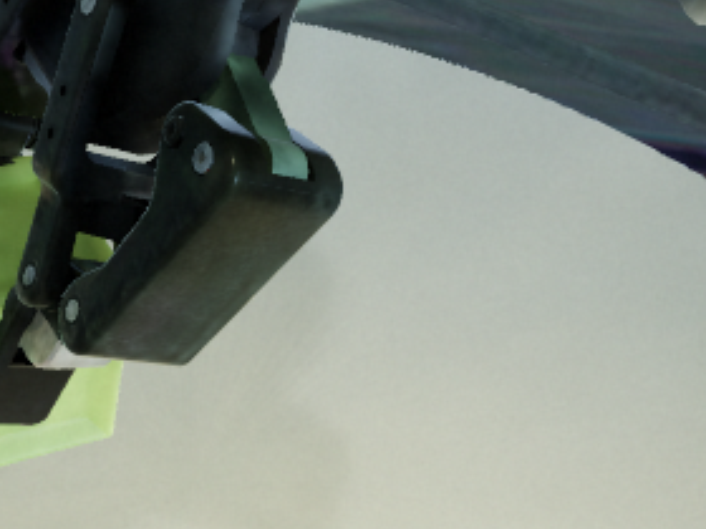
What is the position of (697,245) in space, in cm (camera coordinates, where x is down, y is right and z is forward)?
(-1.1, 21.2, 76.4)

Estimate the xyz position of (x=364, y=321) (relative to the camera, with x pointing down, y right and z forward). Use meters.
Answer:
(0.031, 0.006, 0.640)

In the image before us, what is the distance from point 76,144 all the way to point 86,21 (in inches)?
0.94

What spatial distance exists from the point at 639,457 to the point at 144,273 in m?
0.442

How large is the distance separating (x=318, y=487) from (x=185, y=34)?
35.8cm

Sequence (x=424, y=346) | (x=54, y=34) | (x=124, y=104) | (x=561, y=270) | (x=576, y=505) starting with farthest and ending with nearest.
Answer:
(x=561, y=270) > (x=424, y=346) > (x=576, y=505) > (x=54, y=34) > (x=124, y=104)

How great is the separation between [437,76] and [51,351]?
25.82 inches

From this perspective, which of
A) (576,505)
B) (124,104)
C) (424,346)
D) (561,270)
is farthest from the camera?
(561,270)

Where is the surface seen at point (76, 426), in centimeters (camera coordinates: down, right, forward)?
(4.1, -7.0, 29.5)

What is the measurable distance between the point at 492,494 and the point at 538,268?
18.7cm

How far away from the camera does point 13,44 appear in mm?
257

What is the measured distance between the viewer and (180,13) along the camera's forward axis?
0.711 feet

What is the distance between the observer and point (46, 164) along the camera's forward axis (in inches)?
9.09

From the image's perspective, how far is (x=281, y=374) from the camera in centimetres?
59.5

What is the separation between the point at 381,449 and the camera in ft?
1.868

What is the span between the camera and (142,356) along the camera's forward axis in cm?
23.3

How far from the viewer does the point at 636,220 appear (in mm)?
772

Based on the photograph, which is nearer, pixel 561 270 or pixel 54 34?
pixel 54 34

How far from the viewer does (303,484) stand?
0.541 meters

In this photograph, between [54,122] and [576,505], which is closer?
[54,122]

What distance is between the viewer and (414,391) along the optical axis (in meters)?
0.606

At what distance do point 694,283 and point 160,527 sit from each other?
37.9cm
